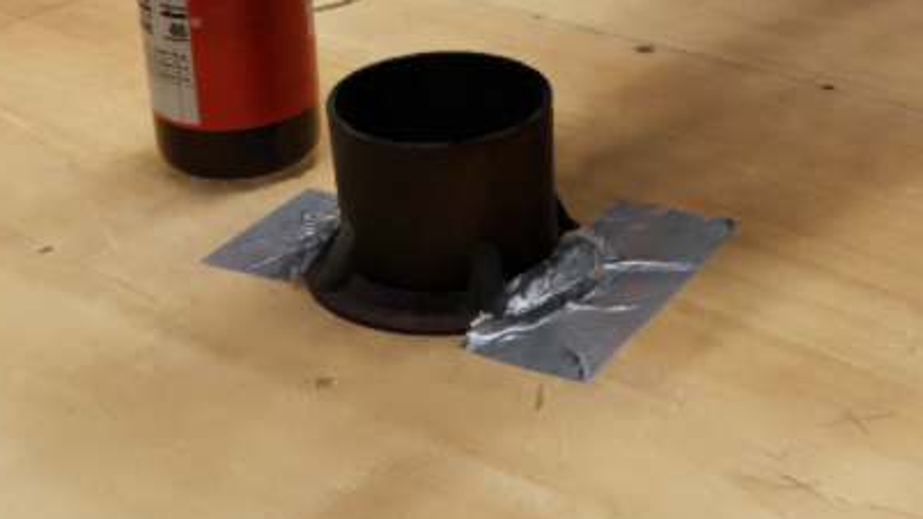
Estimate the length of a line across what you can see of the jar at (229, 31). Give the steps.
Real size ~ 7.0 cm
Endpoints: (142, 41), (314, 22)
Size in the image = sqrt((314 - 142)**2 + (41 - 22)**2) = 173 px
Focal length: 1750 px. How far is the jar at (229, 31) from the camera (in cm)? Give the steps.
Depth = focal length * real size / size in the image = 1750 * 7.0 / 173 = 70.8 cm
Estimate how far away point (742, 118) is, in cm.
73.4
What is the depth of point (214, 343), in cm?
60.4
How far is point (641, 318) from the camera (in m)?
0.594
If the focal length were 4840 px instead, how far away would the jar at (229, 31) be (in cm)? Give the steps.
Depth = focal length * real size / size in the image = 4840 * 7.0 / 173 = 195.8 cm
